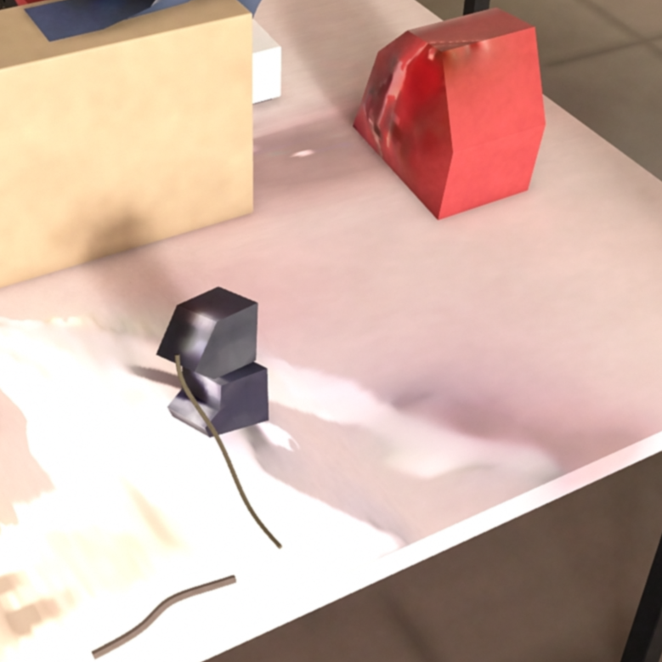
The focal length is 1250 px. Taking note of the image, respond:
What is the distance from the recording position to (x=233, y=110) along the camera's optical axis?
1.45 m

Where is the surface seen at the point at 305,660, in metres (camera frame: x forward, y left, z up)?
(1.928, 0.040, -0.512)

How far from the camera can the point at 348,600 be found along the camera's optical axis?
201.9 cm

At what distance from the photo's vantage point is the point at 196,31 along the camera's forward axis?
4.456ft

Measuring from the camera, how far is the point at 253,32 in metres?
1.73

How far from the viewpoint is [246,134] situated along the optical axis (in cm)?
147.7

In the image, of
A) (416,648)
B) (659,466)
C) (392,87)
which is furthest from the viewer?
(659,466)

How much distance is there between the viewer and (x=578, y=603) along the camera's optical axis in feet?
6.66

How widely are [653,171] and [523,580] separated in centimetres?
132.3

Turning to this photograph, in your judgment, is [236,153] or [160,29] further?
[236,153]

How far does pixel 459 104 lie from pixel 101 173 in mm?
436

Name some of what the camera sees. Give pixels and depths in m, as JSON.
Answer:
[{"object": "brown carton", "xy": [107, 119], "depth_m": 1.367}]

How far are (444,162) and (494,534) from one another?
842 millimetres

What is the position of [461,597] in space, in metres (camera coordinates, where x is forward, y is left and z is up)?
(2.031, -0.214, -0.436)

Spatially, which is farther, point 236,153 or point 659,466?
point 659,466

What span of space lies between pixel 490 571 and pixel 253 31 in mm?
958

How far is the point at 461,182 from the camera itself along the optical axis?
1540mm

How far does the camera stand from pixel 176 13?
1.37 meters
